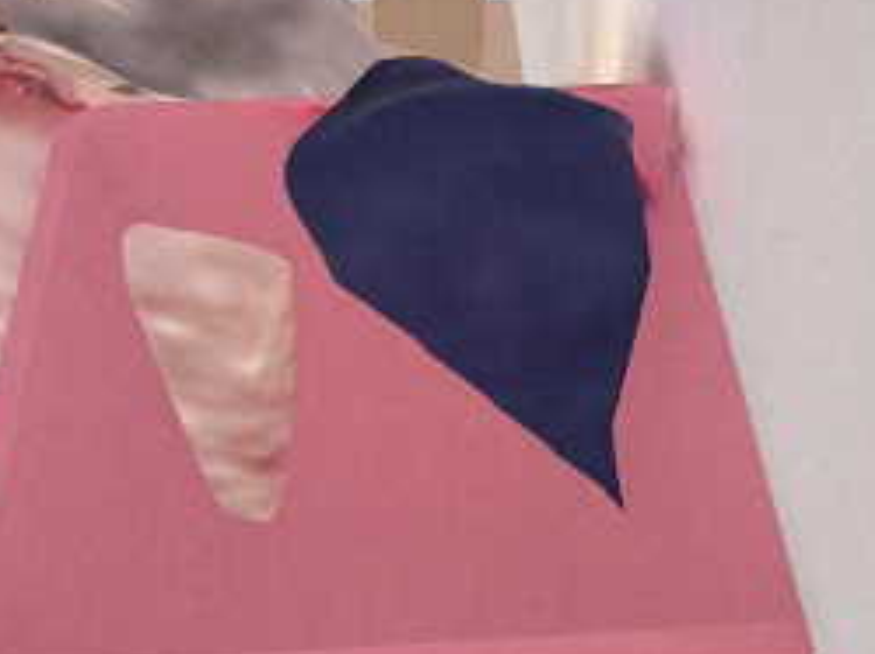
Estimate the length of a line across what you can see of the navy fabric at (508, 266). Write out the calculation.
Physical span ≈ 15.0 cm
Endpoints: (434, 359), (626, 119)
Span in pixels = √((626 − 434)² + (359 − 119)²) = 307 px
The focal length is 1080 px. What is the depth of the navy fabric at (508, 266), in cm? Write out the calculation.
Distance = focal length × physical span ÷ span in pixels = 1080 × 15.0 ÷ 307 = 52.8 cm
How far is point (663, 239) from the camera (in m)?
0.574
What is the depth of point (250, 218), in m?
0.616
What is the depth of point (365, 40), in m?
0.696
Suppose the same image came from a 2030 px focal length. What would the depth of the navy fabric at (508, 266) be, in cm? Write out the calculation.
Distance = focal length × physical span ÷ span in pixels = 2030 × 15.0 ÷ 307 = 99.2 cm
